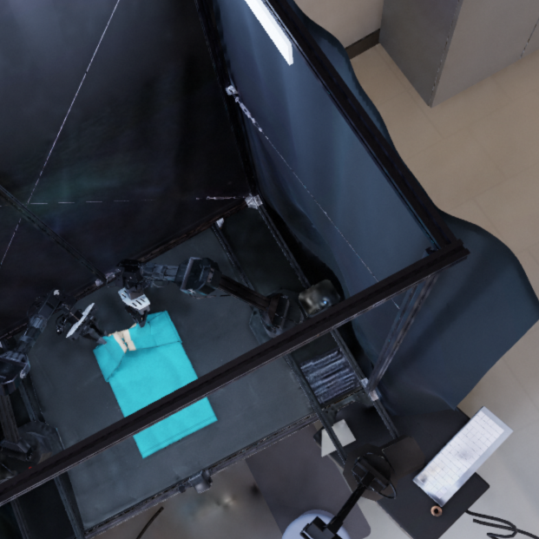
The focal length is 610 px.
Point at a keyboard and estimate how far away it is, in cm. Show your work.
Position in the image: (438, 481)
Edges: (427, 493), (499, 417)
Apparent span = sqrt((499 - 427)^2 + (493 - 417)^2) = 105 px
Real span: about 34.3 cm
Distance = focal length * real span / apparent span = 610 * 34.3 / 105 = 199.3 cm
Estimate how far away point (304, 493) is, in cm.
255.1
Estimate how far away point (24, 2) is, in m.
1.062
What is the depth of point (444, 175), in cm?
276.6
